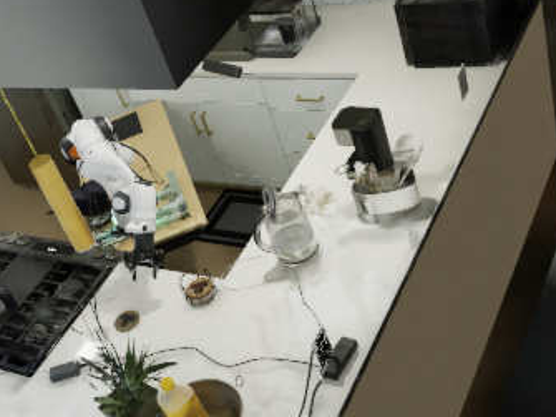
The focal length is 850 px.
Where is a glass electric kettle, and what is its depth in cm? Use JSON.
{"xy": [279, 216], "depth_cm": 290.5}
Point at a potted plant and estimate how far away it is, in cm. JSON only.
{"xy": [145, 396], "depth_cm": 257.4}
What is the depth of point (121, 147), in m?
3.600
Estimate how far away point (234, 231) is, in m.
4.761
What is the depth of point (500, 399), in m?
3.372
